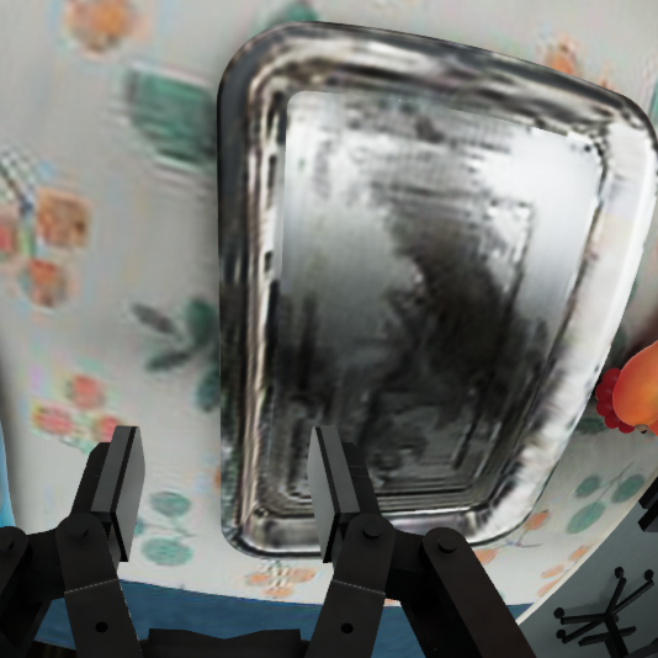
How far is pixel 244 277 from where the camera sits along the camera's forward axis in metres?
0.17

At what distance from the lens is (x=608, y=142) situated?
0.18 meters

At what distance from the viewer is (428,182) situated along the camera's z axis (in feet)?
0.59

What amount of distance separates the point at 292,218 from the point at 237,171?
0.03 metres

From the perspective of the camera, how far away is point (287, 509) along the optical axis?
0.25m

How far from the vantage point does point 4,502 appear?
190 millimetres

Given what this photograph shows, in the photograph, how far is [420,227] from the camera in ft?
0.62

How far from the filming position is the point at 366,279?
0.641 feet

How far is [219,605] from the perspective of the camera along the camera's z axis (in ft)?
0.98

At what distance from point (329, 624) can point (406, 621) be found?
1.079 feet

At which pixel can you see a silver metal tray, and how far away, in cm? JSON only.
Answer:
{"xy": [487, 306], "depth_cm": 21.1}

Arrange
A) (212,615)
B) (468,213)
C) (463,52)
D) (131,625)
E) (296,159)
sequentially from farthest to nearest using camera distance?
(212,615) > (468,213) > (296,159) > (463,52) > (131,625)

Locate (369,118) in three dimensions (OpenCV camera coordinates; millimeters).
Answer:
(17, -75, 166)

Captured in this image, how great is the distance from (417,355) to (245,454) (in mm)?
90

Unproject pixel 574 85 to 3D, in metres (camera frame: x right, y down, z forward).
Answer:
(0.096, -0.091, 0.154)

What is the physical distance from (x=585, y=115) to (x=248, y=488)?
0.752 ft

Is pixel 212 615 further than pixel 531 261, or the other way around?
pixel 212 615

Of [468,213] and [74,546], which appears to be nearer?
[74,546]
